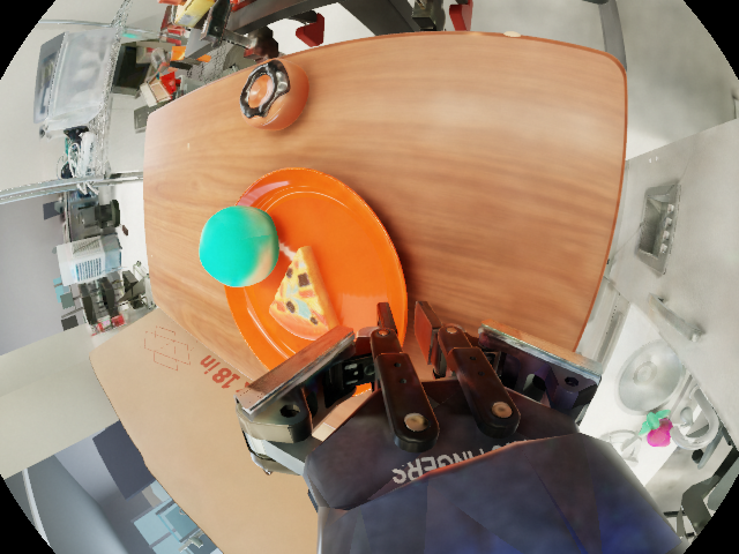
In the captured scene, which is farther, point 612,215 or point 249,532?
point 249,532

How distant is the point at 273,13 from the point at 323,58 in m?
0.183

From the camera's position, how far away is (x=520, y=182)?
0.454 feet

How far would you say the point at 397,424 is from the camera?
0.067m

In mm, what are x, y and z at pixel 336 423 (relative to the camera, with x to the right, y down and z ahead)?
(-32, 144, 258)

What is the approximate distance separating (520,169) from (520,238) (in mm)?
39

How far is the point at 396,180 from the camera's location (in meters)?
0.173

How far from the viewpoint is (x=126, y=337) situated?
387 millimetres

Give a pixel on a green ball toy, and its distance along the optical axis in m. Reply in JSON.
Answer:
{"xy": [233, 245], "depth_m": 0.181}

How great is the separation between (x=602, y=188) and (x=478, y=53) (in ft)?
0.344

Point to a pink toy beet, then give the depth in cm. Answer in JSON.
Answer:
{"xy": [654, 421], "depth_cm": 29.9}

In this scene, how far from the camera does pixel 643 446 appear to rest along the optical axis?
32.7cm

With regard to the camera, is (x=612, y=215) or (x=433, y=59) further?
(x=433, y=59)

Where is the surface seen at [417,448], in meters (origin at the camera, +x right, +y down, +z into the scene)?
(0.012, 0.042, 0.062)

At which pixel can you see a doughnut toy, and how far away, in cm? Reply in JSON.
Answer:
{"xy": [266, 85], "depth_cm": 17.4}

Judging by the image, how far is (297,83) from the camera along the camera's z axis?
0.169 meters

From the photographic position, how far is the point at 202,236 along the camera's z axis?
18.5cm

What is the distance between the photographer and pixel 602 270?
0.126m

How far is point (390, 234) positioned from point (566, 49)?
166mm

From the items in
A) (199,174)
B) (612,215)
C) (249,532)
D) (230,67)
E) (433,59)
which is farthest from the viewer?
(230,67)

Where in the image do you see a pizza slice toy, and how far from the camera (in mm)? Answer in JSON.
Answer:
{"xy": [298, 291], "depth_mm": 206}
